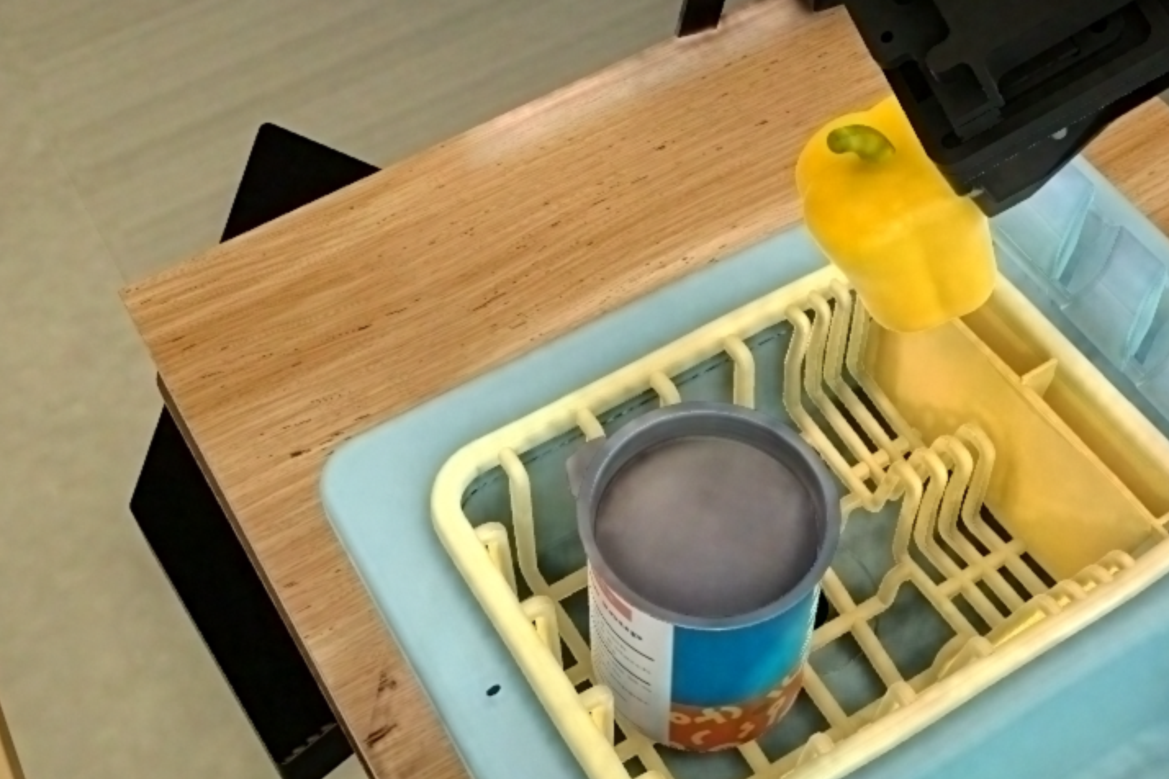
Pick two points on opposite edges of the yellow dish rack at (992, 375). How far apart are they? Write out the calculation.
Physical span ≈ 13.0 cm
Edge pixels: (706, 324), (947, 712)
Span in the image = √((947 − 706)² + (712 − 324)²) = 457 px
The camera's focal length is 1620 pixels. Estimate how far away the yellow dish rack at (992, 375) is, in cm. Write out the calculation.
Distance from the camera = focal length × physical span ÷ span in the image = 1620 × 13.0 ÷ 457 = 46.1 cm
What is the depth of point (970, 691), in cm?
41.0
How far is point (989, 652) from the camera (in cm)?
41.4
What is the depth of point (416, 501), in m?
0.456
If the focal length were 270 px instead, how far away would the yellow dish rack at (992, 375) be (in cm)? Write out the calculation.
Distance from the camera = focal length × physical span ÷ span in the image = 270 × 13.0 ÷ 457 = 7.7 cm
